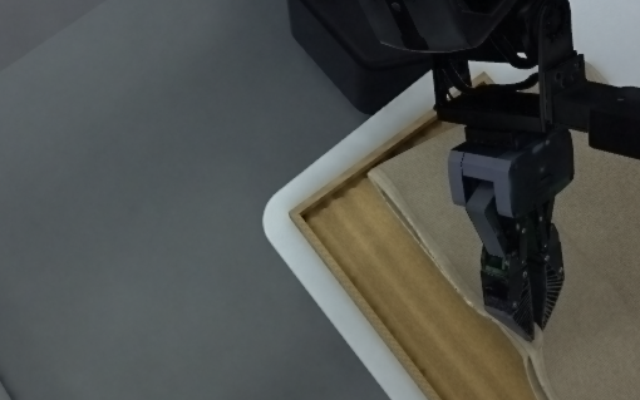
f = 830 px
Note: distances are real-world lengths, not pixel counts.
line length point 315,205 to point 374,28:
13.5 inches
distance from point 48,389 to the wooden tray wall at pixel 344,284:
39.0 inches
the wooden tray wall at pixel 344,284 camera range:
33.3 inches
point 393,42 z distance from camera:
22.0 inches
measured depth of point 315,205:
34.8 inches
